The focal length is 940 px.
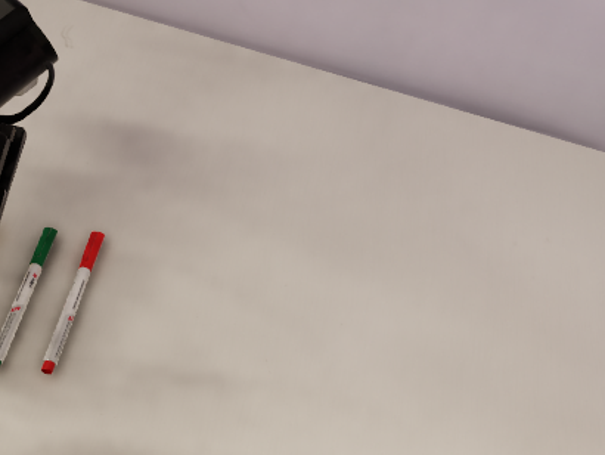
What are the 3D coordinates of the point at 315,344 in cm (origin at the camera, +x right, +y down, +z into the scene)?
(1.1, 10.3, 81.7)

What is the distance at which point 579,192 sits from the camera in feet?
3.30

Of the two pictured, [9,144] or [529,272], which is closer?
[9,144]

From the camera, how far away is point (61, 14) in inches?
39.34

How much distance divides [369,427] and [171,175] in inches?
12.07

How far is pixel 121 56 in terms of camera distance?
980 millimetres

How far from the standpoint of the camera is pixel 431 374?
824 mm

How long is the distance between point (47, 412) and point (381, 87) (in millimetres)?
516

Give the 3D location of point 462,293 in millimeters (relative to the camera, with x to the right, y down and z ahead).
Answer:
(153, 63, 887)

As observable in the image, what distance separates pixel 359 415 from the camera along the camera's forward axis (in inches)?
30.85

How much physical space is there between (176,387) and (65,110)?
1.036 ft

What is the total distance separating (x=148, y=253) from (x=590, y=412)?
1.390 ft

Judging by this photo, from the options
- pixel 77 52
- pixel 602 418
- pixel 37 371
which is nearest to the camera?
pixel 37 371

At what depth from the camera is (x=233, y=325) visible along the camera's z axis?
0.81m

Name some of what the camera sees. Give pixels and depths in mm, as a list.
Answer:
- white pen (75, 297): 783 mm

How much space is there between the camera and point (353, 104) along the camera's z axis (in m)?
1.01

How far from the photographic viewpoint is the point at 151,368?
0.77 m

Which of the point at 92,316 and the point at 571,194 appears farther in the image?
the point at 571,194
